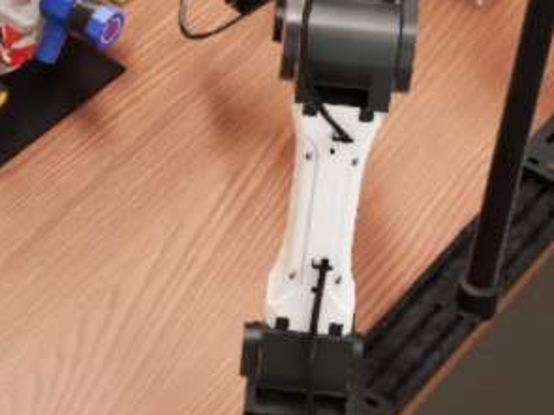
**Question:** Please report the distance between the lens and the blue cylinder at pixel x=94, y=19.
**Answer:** 2.45 m

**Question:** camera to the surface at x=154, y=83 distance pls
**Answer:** 2.58 m

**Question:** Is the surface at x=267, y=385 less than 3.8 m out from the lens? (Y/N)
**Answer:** Y

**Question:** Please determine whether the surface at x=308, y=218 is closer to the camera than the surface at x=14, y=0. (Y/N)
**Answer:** Y

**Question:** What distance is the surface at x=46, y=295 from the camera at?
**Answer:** 2.38 m

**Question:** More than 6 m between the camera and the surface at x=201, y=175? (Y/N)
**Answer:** N

